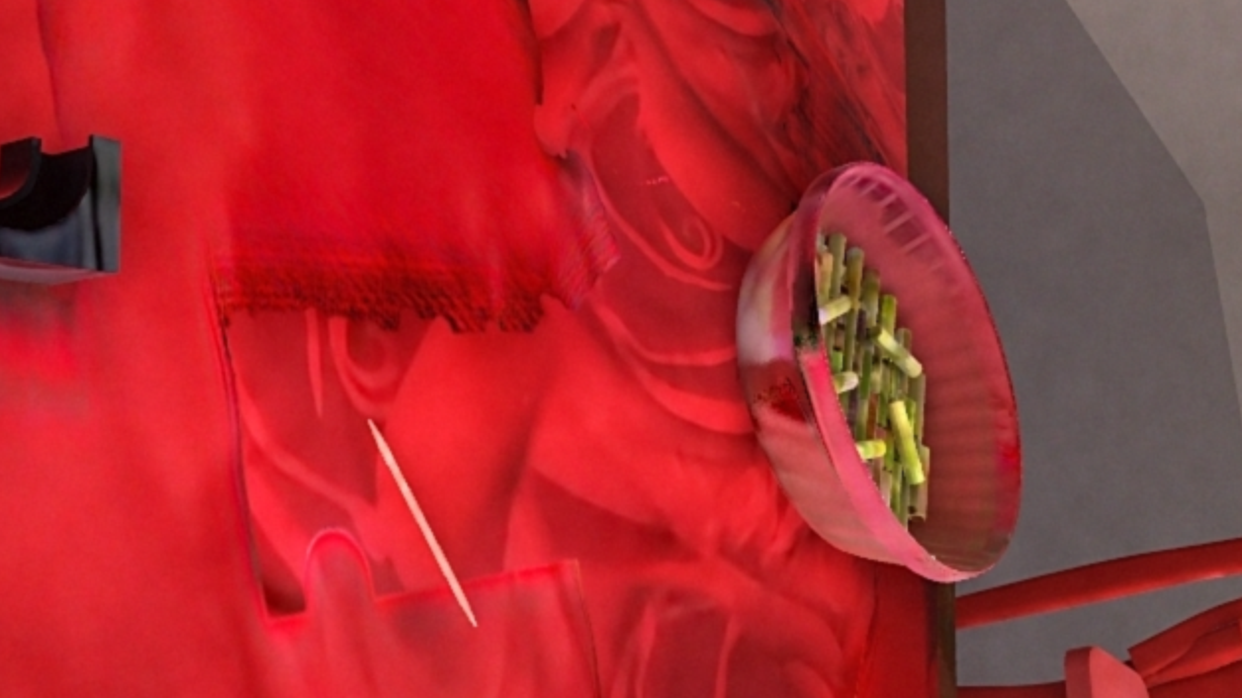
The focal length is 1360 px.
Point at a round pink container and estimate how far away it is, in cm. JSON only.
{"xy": [977, 398], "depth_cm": 63.1}
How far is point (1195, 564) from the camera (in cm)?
137.9
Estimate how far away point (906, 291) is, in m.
0.633
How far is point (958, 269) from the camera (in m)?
0.628
